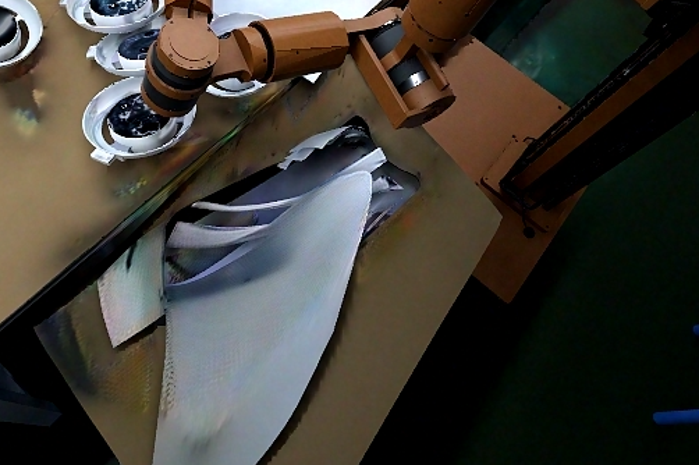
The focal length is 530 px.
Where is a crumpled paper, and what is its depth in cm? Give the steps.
Position in the image: (259, 318)
Edge pixels: (151, 229), (309, 379)
Span in the image = √((309 − 151)² + (379 − 229)²) = 218 px
True span ≈ 29.1 cm
Depth = focal length × true span ÷ span in the image = 530 × 29.1 ÷ 218 = 70.7 cm
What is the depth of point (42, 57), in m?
0.763
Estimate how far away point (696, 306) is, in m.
1.564
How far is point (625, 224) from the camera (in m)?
1.647
